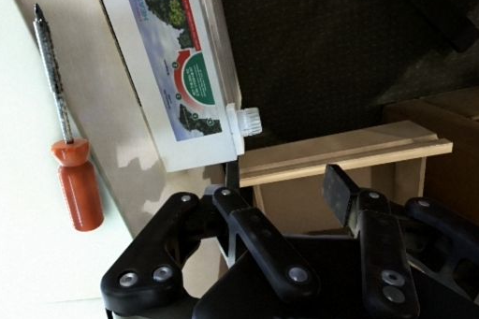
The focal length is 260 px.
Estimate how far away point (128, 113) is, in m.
0.360
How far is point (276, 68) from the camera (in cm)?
91.6
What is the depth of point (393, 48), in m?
0.860
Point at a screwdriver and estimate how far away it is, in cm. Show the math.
Position in the image: (73, 179)
Endpoints: (35, 21), (92, 229)
Apparent span = sqrt((92 - 35)**2 + (229 - 21)**2) = 216 px
Physical span ~ 17.3 cm
Depth = focal length * physical span / apparent span = 260 * 17.3 / 216 = 20.8 cm
